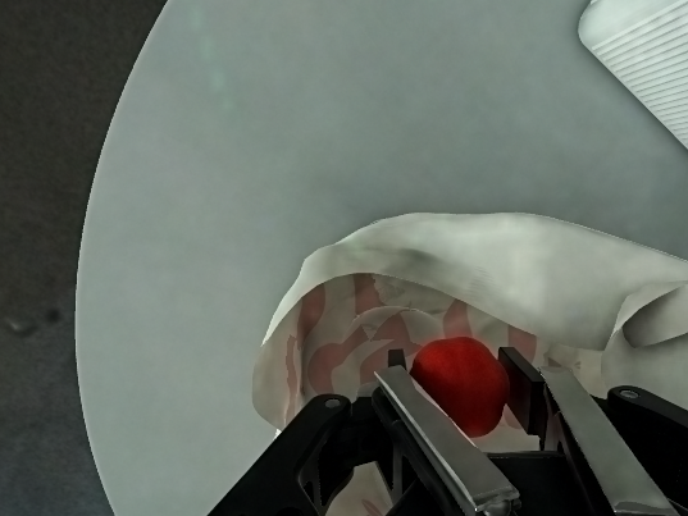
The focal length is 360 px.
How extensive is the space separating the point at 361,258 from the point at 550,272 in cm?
9.2

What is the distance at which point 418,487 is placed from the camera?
3.09 inches

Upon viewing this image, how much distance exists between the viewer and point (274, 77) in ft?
0.83

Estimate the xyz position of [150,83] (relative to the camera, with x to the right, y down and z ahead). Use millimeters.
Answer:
(-117, -106, 254)

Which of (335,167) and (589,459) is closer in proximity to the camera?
(589,459)

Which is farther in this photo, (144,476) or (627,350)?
(144,476)

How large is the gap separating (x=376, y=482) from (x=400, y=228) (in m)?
0.23

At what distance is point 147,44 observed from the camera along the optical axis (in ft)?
0.82

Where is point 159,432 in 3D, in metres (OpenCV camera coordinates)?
(-0.146, 0.142, 0.300)

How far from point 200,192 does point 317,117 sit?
9.4 centimetres

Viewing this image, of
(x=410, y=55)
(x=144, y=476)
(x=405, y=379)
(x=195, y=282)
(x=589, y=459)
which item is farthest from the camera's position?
(x=144, y=476)

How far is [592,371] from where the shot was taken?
0.872 ft

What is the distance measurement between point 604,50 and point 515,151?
0.08 m

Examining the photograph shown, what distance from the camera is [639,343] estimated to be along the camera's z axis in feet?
0.48

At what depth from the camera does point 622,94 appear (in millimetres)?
255

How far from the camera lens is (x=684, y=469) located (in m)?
0.08

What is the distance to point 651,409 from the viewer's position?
93 millimetres

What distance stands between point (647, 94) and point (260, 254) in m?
0.30

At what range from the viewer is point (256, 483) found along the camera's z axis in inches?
3.14

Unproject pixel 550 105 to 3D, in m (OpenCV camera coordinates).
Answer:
(0.150, -0.109, 0.256)

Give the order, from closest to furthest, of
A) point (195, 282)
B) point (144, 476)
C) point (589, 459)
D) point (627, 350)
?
point (589, 459)
point (627, 350)
point (195, 282)
point (144, 476)

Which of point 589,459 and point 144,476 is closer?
point 589,459

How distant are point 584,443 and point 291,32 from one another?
0.877 ft
